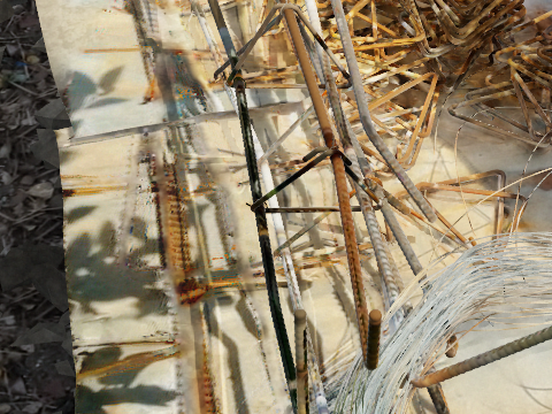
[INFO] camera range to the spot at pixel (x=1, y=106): 3.49 meters.
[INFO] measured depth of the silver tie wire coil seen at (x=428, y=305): 1.67 meters.
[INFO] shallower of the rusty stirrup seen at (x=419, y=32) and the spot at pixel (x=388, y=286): The spot at pixel (x=388, y=286).
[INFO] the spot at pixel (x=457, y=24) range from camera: 2.07 meters.
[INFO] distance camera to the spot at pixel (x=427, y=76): 2.06 meters.
